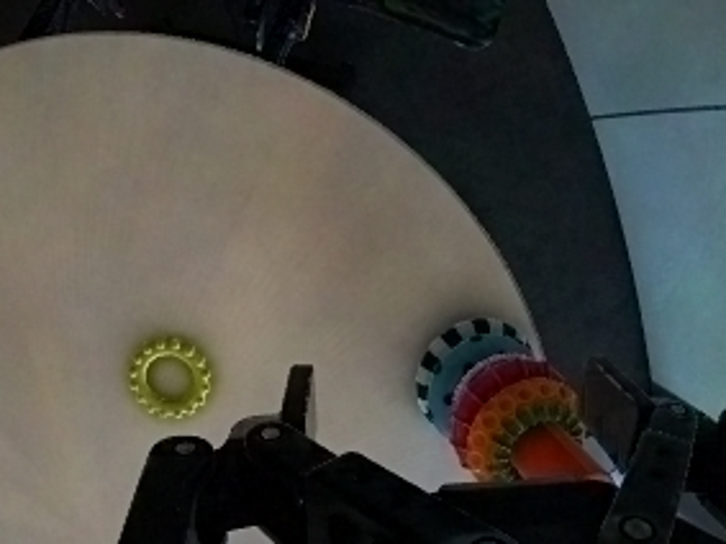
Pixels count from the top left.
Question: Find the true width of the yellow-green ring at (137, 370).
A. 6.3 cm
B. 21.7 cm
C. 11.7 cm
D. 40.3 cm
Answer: A

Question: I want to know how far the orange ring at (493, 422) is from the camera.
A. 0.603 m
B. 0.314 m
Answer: B

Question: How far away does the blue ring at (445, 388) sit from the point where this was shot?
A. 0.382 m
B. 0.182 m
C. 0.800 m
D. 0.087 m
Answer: A

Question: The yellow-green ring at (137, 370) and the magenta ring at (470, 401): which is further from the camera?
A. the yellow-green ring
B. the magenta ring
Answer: A

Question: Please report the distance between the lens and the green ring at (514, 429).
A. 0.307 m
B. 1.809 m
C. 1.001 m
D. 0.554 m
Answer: A

